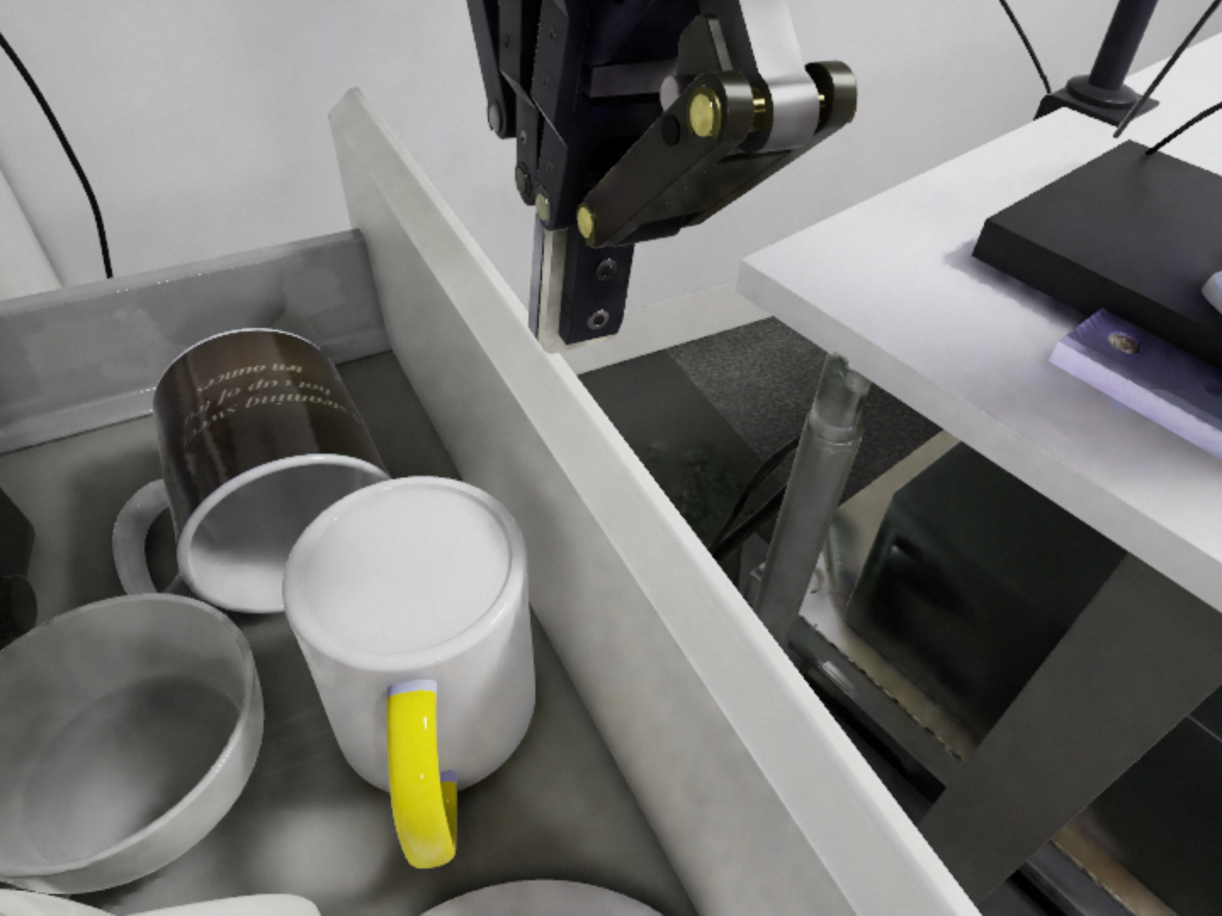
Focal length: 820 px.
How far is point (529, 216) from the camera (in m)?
1.283
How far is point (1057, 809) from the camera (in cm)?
56.5
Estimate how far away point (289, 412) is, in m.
0.338
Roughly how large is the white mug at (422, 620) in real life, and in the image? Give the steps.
Actual span: about 12.1 cm
Endpoints: (368, 486), (486, 776)
Span in the image = sqrt((486 - 368)^2 + (776 - 486)^2) = 313 px
